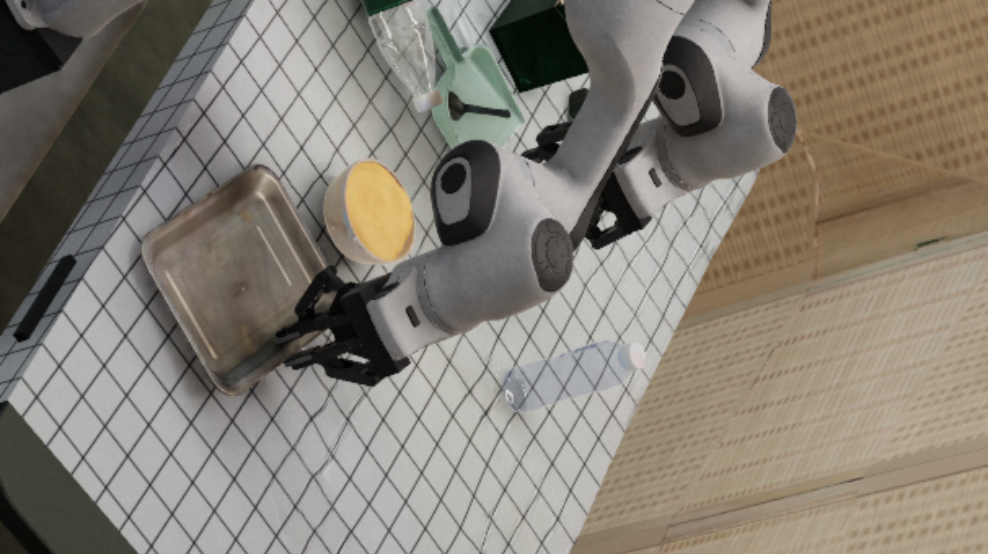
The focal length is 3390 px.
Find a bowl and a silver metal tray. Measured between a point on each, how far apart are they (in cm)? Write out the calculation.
Bowl: pixel (375, 196), depth ≈ 362.2 cm
Silver metal tray: pixel (206, 303), depth ≈ 342.2 cm
Gap across the image ≈ 19.7 cm
Depth gap = 362.2 - 342.2 = 20.0 cm
Distance = sqrt(gap across the image^2 + depth gap^2) = sqrt(19.7^2 + 20.0^2) = 28.1 cm
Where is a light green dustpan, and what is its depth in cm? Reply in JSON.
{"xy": [481, 75], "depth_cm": 392.7}
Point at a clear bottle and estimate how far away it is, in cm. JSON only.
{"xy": [568, 372], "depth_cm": 375.9}
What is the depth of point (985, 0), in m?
4.484
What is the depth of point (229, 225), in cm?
348.8
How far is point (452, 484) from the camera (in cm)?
370.0
